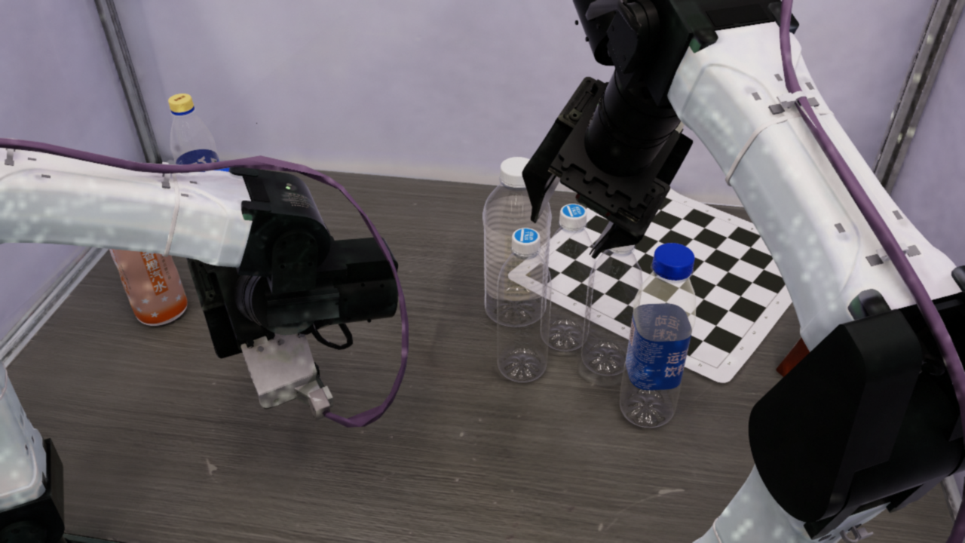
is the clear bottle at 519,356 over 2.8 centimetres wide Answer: Yes
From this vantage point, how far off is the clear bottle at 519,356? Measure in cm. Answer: 92.3 centimetres
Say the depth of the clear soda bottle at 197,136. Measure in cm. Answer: 105.6 centimetres
